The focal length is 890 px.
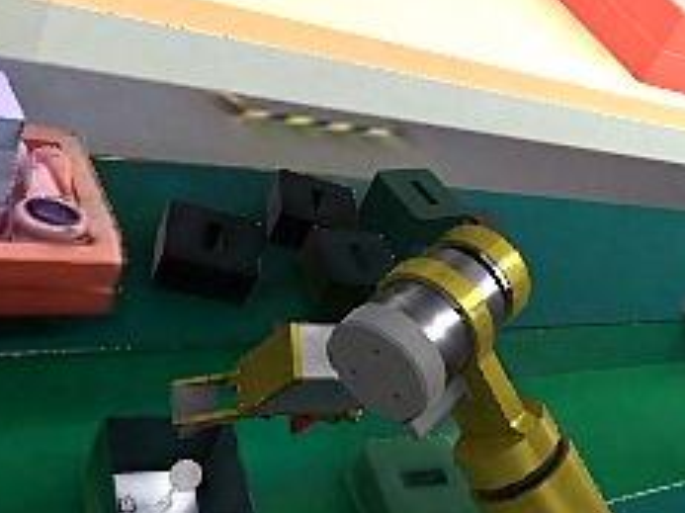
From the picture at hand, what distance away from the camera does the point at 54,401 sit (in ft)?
2.969

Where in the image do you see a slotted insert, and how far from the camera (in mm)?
(318,206), 1261 mm

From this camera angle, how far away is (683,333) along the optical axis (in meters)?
1.426

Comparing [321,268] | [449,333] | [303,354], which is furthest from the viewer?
[321,268]

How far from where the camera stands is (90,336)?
0.979 meters

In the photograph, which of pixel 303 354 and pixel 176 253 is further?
pixel 176 253

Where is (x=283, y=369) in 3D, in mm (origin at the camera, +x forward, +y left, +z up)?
(624, 35, -75)

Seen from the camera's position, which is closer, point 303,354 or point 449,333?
point 449,333

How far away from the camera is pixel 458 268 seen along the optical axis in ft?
1.566

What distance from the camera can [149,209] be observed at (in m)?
1.167

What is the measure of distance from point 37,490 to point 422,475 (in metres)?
0.341

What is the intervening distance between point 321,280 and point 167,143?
1569 mm

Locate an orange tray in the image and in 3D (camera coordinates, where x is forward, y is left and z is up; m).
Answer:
(25, 303), at (0.953, 0.287, -0.045)

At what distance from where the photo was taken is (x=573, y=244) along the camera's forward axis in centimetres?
151.3

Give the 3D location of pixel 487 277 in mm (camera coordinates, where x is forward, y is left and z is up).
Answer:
(480, -79, -11)

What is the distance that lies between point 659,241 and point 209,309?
0.963 metres

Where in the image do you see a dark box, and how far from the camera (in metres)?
(220, 458), 0.863 metres

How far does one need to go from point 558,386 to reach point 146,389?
53.3 cm

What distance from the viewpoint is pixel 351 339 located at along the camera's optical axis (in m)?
0.460

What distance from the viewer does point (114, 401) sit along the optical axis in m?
0.926
